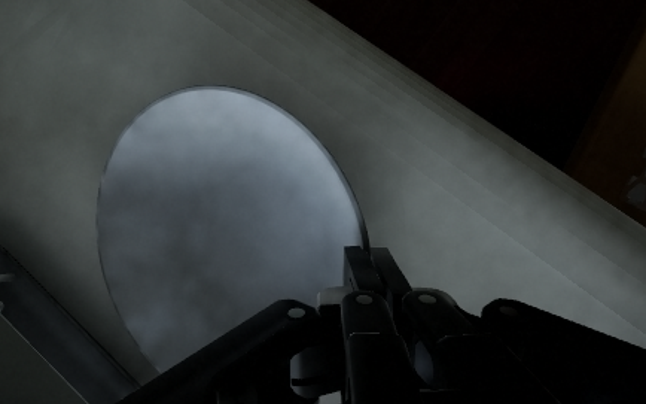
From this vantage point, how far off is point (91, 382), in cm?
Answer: Point (91, 382) sits about 26.4 centimetres away.
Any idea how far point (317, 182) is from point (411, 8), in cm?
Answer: Roughly 99.0 centimetres.
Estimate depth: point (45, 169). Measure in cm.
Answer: About 27.6 centimetres from the camera.
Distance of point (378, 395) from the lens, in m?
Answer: I'd estimate 0.082 metres.
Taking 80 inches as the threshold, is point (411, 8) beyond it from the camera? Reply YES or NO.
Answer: NO.
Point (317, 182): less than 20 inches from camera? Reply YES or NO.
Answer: YES.
